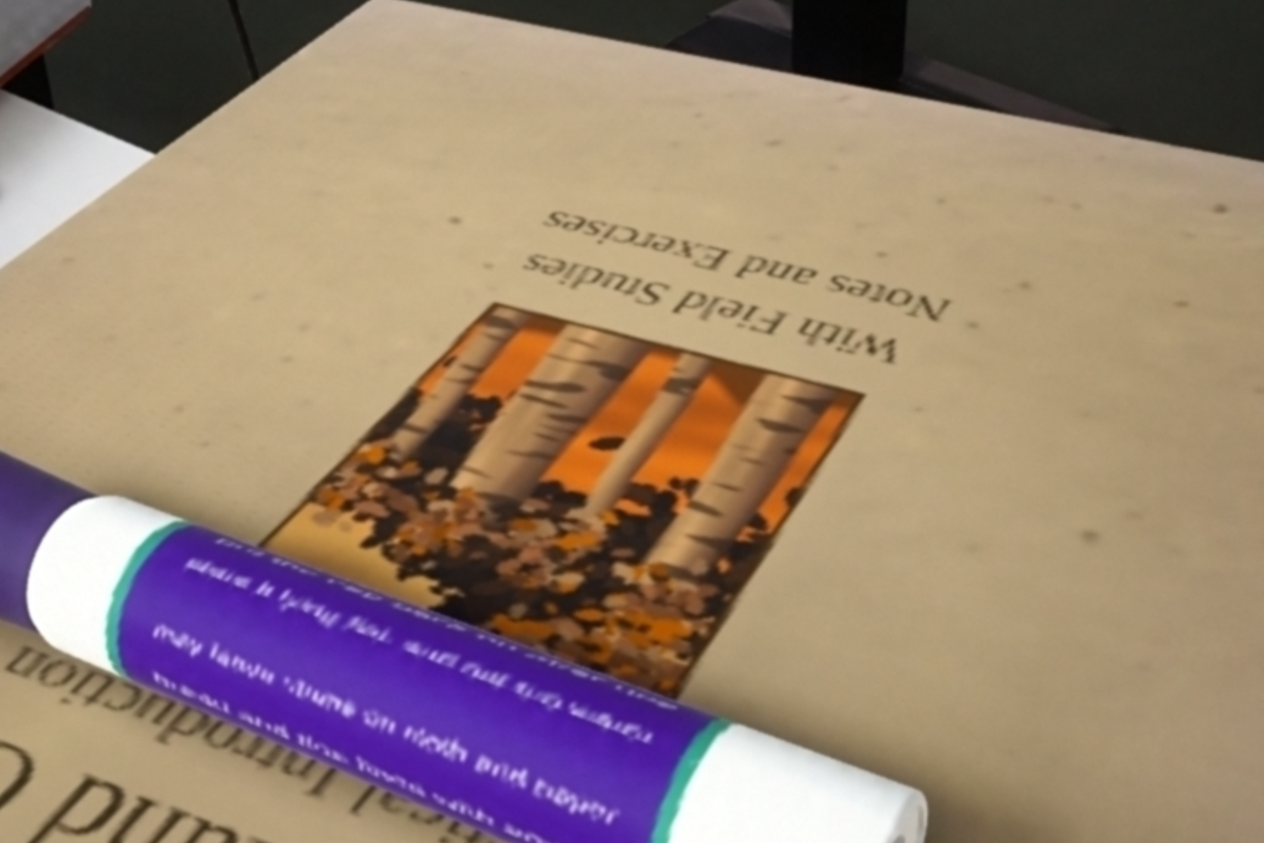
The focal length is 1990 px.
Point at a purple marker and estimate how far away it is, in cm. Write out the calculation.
Position in the image: (564, 796)
Edges: (435, 811), (509, 640)
Span in pixels = √((509 - 435)² + (811 - 640)²) = 186 px
Physical span ≈ 1.7 cm
Distance = focal length · physical span / span in pixels = 1990 · 1.7 / 186 = 18.2 cm
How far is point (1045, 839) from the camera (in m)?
0.19
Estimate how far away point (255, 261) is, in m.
0.28
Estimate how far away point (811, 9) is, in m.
1.56
